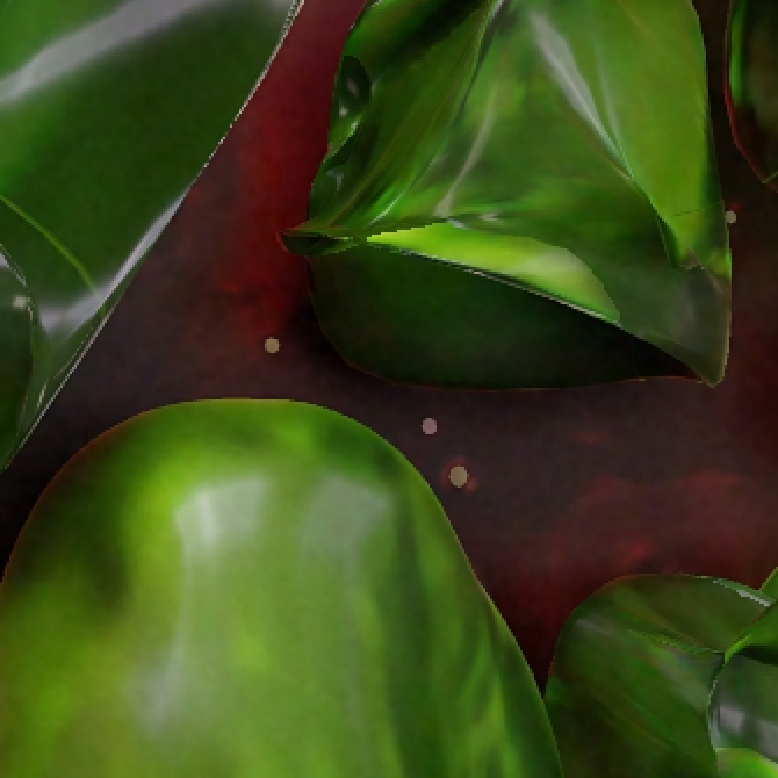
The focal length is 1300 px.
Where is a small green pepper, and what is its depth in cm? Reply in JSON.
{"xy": [514, 270], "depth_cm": 17.4}
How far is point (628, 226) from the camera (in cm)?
17.7
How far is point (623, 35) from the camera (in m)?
0.17
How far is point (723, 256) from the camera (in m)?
0.20
